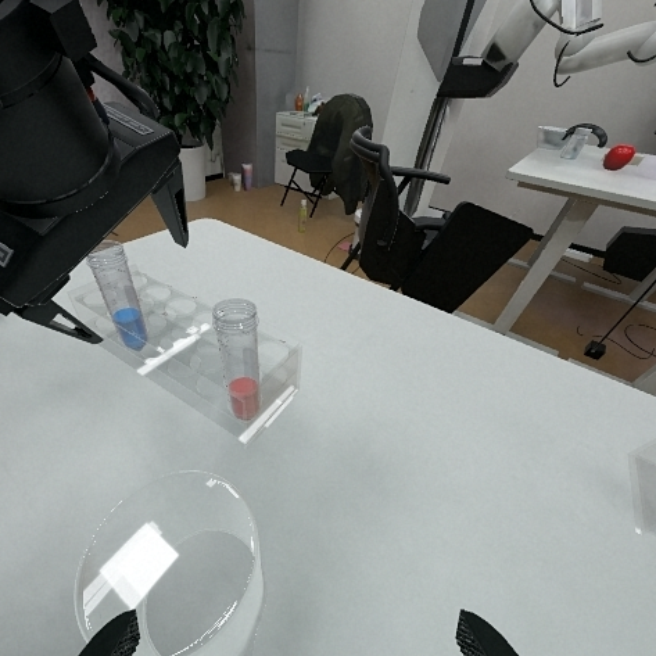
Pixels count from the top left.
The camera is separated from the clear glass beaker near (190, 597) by 92 millimeters.
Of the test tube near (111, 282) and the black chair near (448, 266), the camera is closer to the test tube.
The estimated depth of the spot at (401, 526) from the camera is 217 millimeters.
